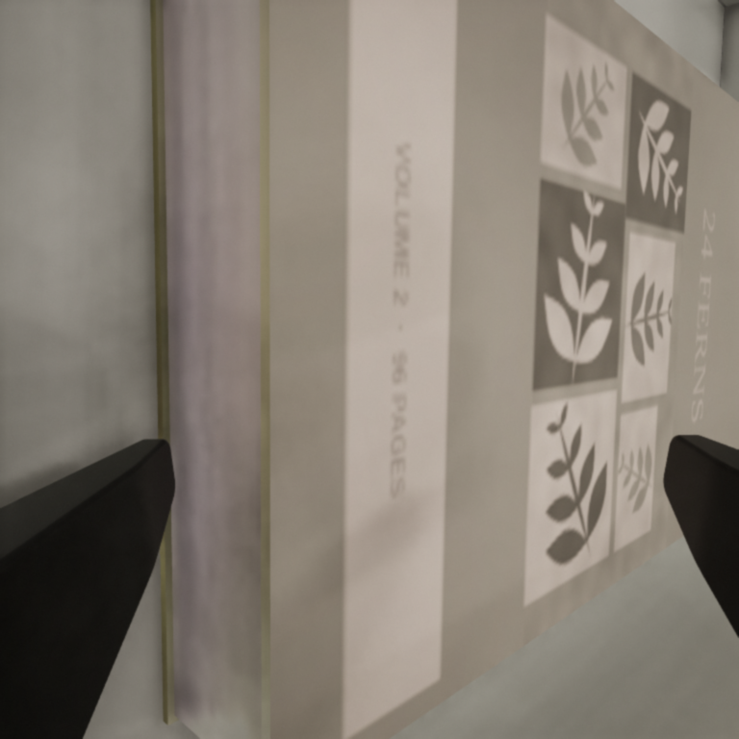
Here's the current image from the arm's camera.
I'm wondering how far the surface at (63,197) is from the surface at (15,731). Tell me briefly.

Close to 3.3 inches.

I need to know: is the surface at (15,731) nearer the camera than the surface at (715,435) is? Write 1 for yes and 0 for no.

1

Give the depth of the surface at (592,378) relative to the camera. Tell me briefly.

7.3 inches, roughly.

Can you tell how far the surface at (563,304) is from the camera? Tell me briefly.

Looks like 6.7 inches.

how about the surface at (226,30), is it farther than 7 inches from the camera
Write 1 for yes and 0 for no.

0

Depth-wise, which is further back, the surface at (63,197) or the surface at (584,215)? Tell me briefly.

The surface at (584,215) is the more distant one.

